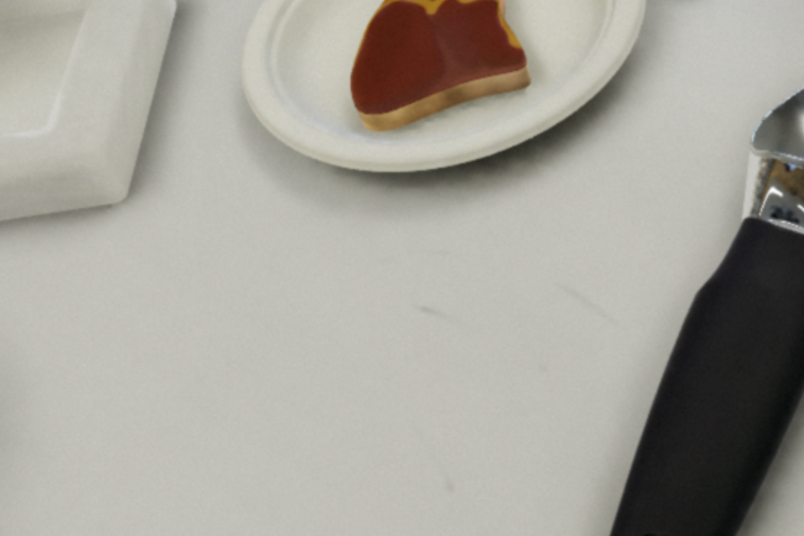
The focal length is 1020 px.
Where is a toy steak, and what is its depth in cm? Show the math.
Pixel: (430, 16)
Opposite edges: (355, 57), (505, 7)
Size in pixels = √((505 - 355)² + (57 - 7)²) = 158 px
Physical size ≈ 5.8 cm
Depth = focal length · physical size / size in pixels = 1020 · 5.8 / 158 = 37.4 cm
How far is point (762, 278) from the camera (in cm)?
27.0
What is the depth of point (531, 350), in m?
0.303
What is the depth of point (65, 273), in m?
0.364
